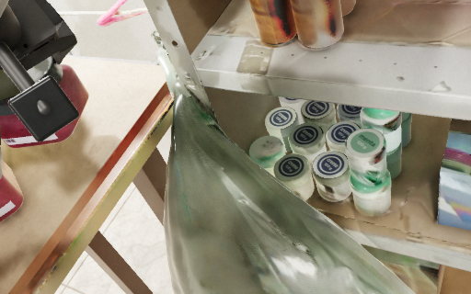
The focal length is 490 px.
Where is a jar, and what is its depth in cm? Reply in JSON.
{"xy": [372, 157], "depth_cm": 65.0}
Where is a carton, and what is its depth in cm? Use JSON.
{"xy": [464, 148], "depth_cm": 61.9}
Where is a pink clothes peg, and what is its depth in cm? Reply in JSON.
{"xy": [103, 19], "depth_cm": 70.9}
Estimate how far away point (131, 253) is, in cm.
166.3
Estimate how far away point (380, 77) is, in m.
0.502
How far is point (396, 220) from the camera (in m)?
0.714
